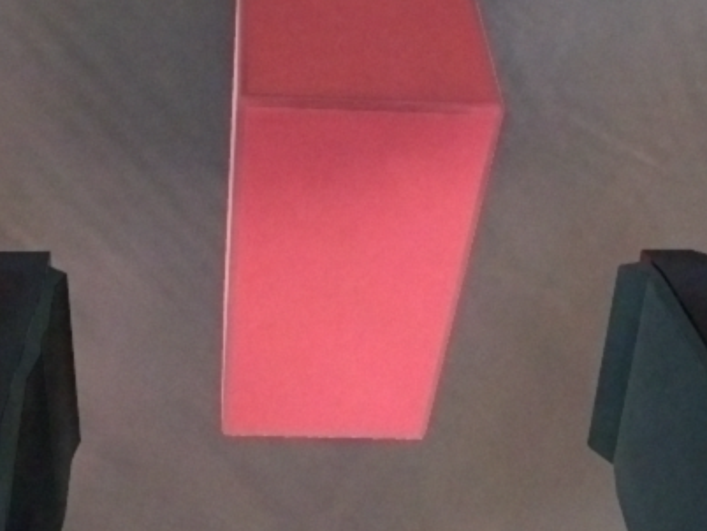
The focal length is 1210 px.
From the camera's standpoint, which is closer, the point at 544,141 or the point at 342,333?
the point at 342,333

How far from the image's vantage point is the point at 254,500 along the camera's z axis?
0.921 ft

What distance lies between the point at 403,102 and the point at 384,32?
0.48 inches

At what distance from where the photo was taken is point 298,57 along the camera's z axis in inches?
5.20

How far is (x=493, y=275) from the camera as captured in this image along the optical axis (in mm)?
231

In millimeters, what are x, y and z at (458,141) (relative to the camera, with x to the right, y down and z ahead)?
(11, -14, 132)

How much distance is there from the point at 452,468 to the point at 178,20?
133 millimetres

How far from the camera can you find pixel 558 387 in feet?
0.844

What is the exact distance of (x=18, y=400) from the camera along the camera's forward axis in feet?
0.290

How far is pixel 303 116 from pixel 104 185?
0.290 feet

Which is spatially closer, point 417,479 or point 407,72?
point 407,72

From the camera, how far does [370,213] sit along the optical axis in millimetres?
139

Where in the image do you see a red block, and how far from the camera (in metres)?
[329, 334], 0.154 metres

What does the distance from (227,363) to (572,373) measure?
11.5cm

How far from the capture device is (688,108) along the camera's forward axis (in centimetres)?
20.5

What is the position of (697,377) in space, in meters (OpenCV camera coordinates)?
(0.026, 0.008, 0.095)

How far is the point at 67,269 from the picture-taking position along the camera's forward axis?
22.2cm
